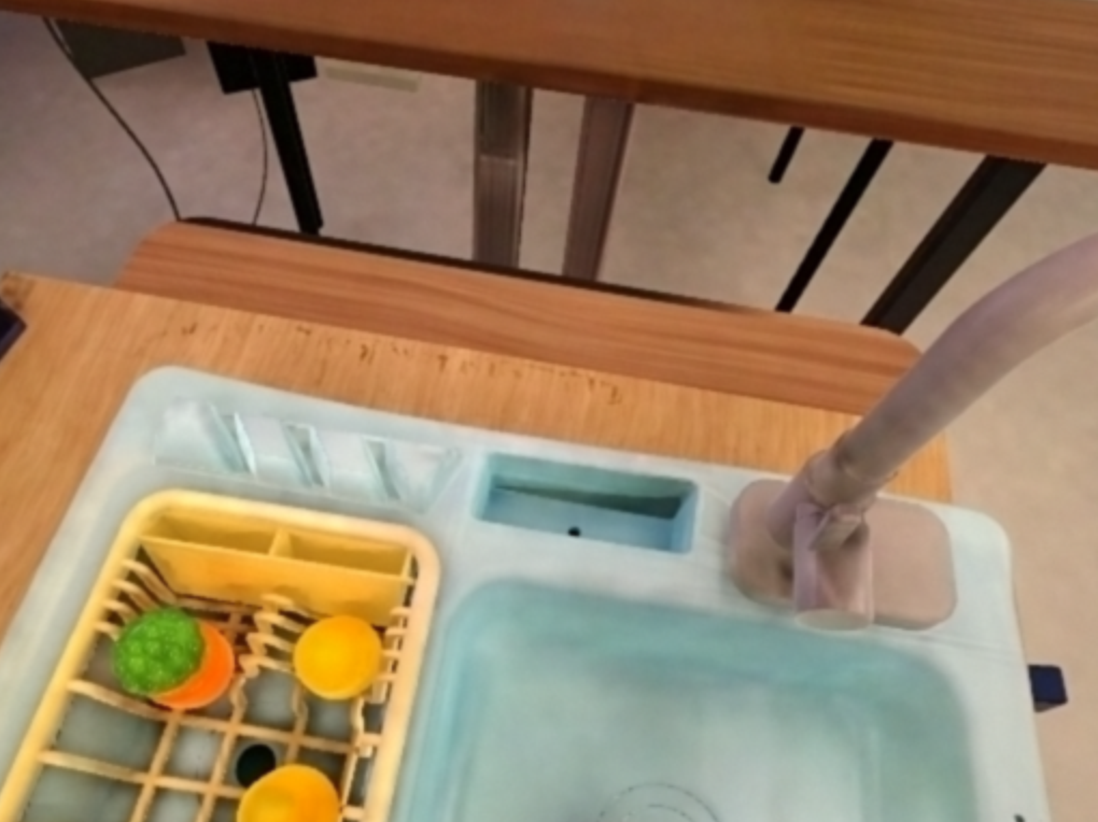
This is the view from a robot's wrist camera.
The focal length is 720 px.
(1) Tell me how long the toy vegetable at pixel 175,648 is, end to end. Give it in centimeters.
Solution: 5 cm
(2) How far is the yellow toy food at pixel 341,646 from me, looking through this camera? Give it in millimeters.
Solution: 263 mm
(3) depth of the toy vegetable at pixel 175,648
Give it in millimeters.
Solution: 260 mm
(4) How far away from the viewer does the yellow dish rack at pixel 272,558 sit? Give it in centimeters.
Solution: 28 cm
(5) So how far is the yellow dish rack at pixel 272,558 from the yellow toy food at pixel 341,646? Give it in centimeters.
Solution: 5 cm
